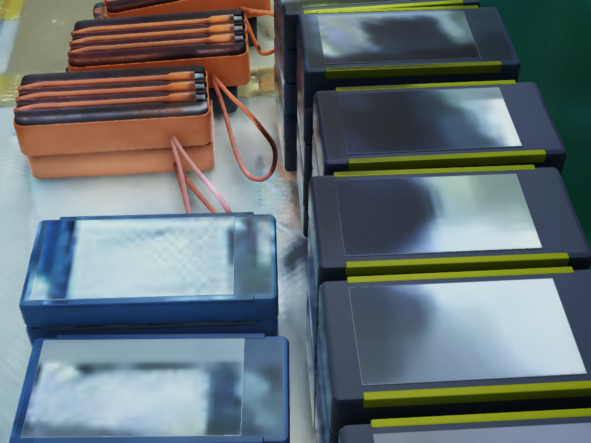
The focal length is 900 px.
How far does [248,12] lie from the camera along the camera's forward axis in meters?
0.808

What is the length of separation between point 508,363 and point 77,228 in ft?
0.939

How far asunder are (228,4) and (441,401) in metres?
0.518

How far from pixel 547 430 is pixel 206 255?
0.239 meters

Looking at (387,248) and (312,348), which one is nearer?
(387,248)

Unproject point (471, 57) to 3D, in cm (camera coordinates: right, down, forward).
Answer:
(11.5, -10.7, 58.6)

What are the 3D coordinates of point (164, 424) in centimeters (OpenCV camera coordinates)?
(-7.1, 11.0, 48.6)

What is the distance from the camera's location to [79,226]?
1.851 feet

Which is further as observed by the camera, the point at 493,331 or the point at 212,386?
the point at 212,386

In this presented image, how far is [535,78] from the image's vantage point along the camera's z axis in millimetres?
837

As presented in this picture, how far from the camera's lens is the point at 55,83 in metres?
0.710

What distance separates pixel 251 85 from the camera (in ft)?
2.705

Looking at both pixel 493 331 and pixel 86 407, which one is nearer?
pixel 493 331

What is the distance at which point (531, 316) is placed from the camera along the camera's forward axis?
429 mm

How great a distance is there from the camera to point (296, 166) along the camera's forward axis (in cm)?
73.1

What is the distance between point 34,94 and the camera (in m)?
0.699

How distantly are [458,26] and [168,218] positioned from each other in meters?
0.236
